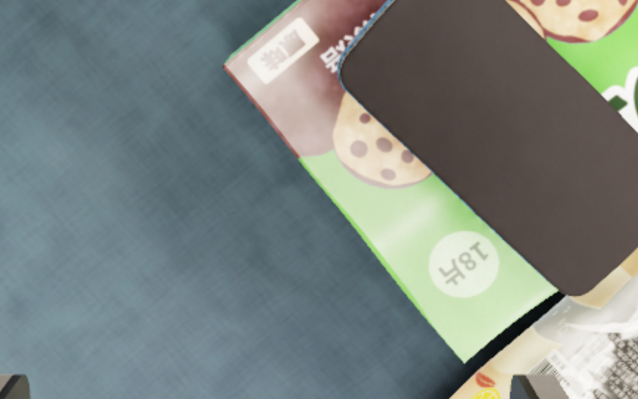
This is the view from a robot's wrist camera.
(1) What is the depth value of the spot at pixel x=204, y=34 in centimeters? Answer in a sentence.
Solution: The depth at the spot at pixel x=204, y=34 is 37.9 centimeters.
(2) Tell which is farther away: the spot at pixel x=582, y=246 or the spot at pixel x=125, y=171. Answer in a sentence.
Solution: From the camera's viewpoint, the farther of the spot at pixel x=582, y=246 and the spot at pixel x=125, y=171 is the spot at pixel x=125, y=171.
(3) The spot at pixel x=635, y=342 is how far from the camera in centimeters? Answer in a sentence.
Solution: The spot at pixel x=635, y=342 sits 35.1 centimeters from the camera.
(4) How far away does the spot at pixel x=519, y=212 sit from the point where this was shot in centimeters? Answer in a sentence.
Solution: The depth of the spot at pixel x=519, y=212 is 31.6 centimeters.
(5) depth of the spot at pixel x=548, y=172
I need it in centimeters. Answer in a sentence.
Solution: In this image, the depth of the spot at pixel x=548, y=172 is roughly 31.4 centimeters.
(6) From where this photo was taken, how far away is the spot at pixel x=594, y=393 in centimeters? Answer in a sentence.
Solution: The depth of the spot at pixel x=594, y=393 is 35.2 centimeters.
